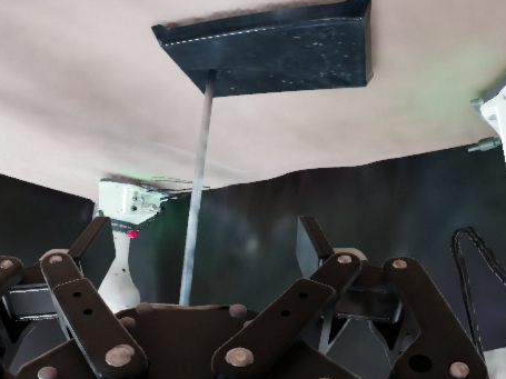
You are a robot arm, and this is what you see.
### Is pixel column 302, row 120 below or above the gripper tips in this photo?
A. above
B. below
A

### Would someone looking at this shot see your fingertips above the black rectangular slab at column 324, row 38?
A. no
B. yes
A

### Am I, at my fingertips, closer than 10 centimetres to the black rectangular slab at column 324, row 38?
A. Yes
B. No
B

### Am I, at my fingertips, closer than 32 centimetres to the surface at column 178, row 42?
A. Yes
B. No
A

